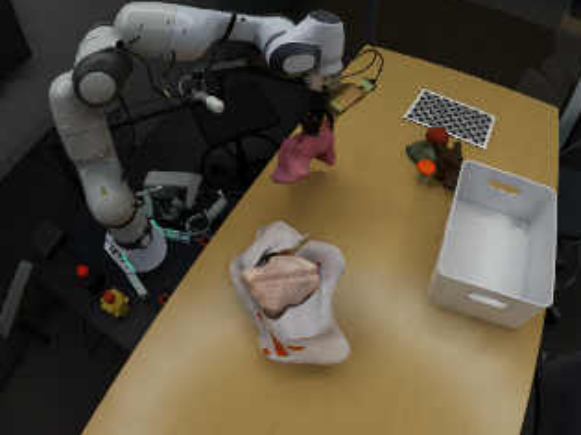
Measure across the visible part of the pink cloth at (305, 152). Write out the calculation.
True span ≈ 16.5 cm
Edge pixels: (276, 166), (333, 141)
Span in pixels = √((333 − 276)² + (166 − 141)²) = 62 px
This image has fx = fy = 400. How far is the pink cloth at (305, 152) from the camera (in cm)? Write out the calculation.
Distance = focal length × true span ÷ span in pixels = 400 × 16.5 ÷ 62 = 106.5 cm
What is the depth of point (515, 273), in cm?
101.7
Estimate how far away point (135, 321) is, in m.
1.019
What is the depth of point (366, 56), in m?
1.665
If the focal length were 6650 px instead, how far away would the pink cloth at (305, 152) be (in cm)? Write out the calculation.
Distance = focal length × true span ÷ span in pixels = 6650 × 16.5 ÷ 62 = 1769.8 cm
